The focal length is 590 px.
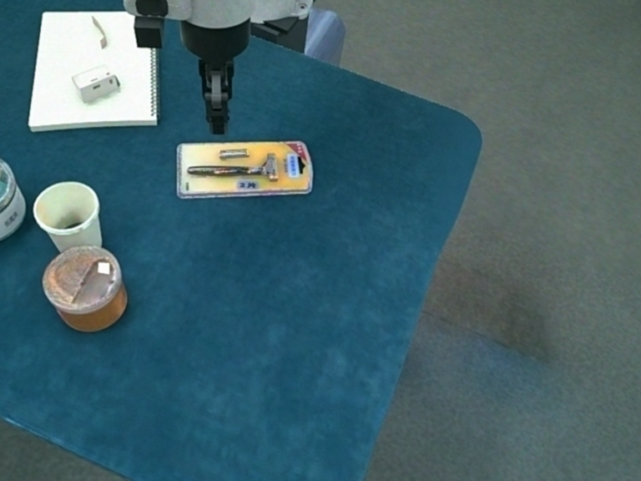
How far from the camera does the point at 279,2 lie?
1.032m

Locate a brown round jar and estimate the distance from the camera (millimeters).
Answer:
[114,310], 704 millimeters

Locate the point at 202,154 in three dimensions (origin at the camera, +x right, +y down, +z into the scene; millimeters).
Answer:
(-175, -128, 874)

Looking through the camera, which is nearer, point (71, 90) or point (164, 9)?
point (164, 9)

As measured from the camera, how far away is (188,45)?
0.625 m

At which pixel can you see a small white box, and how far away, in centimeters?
(99, 86), 88.7 centimeters

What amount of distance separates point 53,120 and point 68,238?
0.255 m

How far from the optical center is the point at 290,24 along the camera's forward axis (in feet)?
3.446

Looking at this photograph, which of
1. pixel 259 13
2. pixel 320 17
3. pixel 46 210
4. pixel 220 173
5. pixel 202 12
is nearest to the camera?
pixel 202 12

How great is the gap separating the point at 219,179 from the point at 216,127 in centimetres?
14.4

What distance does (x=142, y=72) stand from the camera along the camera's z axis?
0.943m

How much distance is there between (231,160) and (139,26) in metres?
0.313

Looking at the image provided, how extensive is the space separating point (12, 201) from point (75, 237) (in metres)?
0.110

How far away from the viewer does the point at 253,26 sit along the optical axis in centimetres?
105.4

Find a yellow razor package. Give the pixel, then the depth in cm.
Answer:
(275, 177), 85.4 cm

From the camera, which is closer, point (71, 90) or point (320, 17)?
point (71, 90)

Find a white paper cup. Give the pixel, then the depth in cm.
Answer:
(61, 219), 76.0 cm

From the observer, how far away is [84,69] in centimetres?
93.1

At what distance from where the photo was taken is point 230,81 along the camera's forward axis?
674 millimetres

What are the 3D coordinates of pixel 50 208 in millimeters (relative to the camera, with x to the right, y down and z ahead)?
(-335, -40, 733)

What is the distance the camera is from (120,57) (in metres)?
0.955
